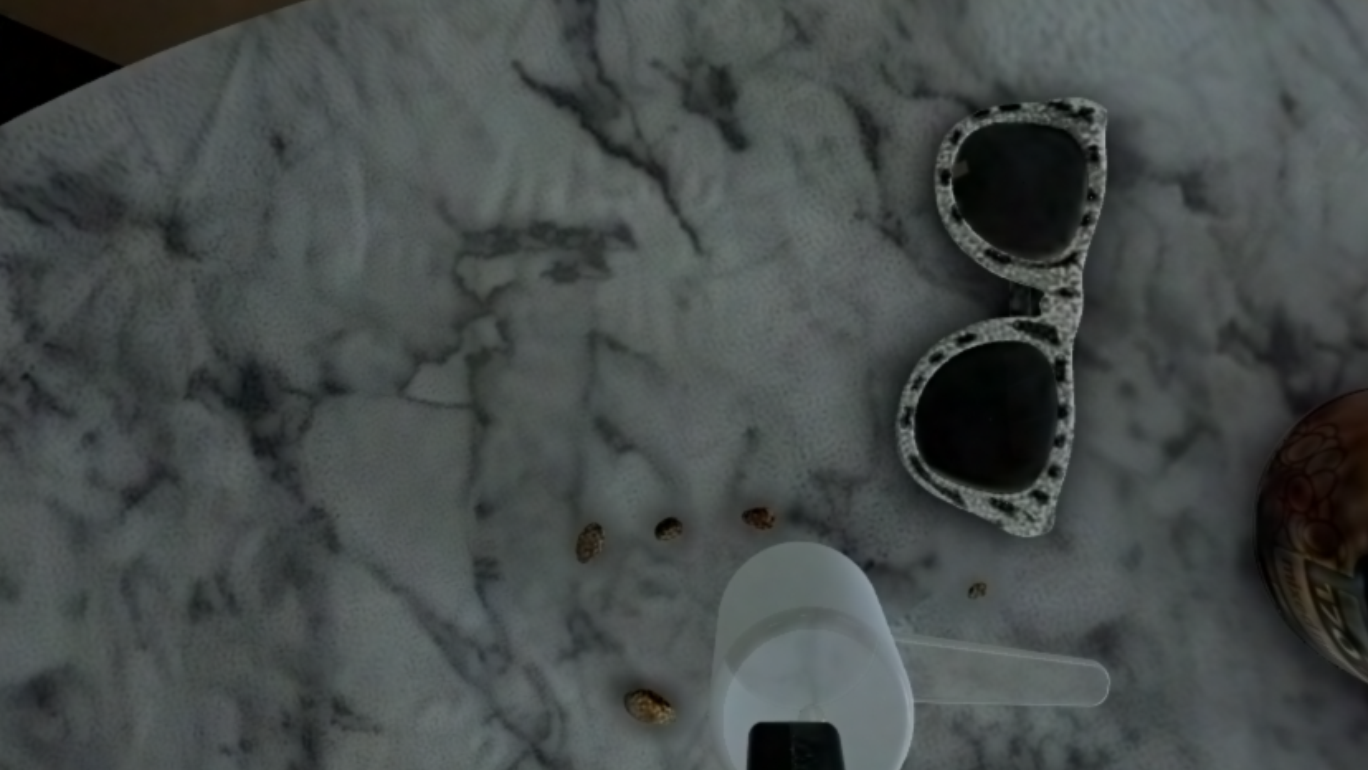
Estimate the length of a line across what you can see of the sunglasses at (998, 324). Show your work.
Physical size ~ 11.4 cm
Edges: (972, 512), (1030, 102)
Apparent size = sqrt((1030 - 972)**2 + (512 - 102)**2) = 414 px
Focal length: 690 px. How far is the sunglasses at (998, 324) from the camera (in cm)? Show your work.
Depth = focal length * physical size / apparent size = 690 * 11.4 / 414 = 19.0 cm
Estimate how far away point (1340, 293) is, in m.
0.202
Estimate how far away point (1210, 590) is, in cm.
19.7
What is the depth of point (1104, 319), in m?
0.202
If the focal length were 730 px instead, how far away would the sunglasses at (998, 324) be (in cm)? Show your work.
Depth = focal length * physical size / apparent size = 730 * 11.4 / 414 = 20.1 cm
